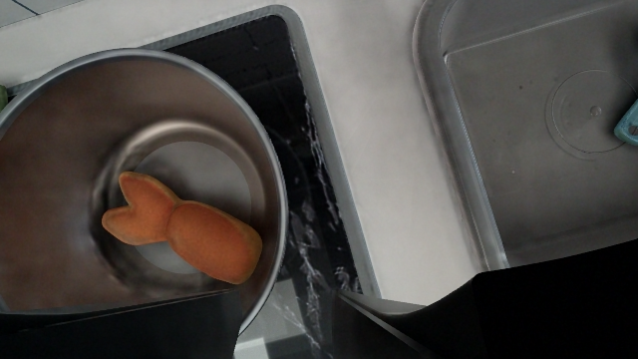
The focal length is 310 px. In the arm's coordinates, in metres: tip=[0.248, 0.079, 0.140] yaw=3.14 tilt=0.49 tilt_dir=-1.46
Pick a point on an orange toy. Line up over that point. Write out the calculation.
Orange toy: at (138, 223)
Spot straight below the gripper: (306, 258)
Offset right in the image ≈ -0.077 m
Offset up in the image ≈ 0.019 m
Image right, in the arm's axes = (cos(yaw), sin(yaw)) = (cos(3.14), sin(3.14)) = (-1.000, 0.002)
Image up, in the arm's axes = (-sin(yaw), cos(yaw)) = (-0.002, -1.000)
Move = offset right × image right + offset up × image up = -0.077 × (-1.000, 0.002) + 0.019 × (-0.002, -1.000) = (0.077, -0.019) m
Target = tip + move = (0.248, 0.079) + (0.077, -0.019) = (0.325, 0.060) m
Length of the move = √(0.077² + (-0.019)²) = 0.079 m
Lined up to begin with (within 0.02 m)? 0.079 ≥ 0.02, so no
